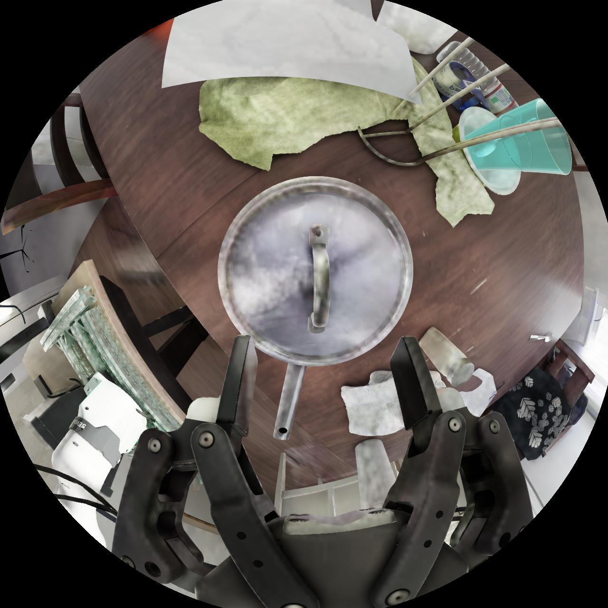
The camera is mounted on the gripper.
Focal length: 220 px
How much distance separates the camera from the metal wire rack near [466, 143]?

Approximately 12.2 centimetres

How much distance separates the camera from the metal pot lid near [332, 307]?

Approximately 20.7 centimetres

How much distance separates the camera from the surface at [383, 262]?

Approximately 19.4 centimetres

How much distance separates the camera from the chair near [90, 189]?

Approximately 20.4 centimetres

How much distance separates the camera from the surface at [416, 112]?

Approximately 18.0 centimetres

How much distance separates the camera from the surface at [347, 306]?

Approximately 20.7 centimetres

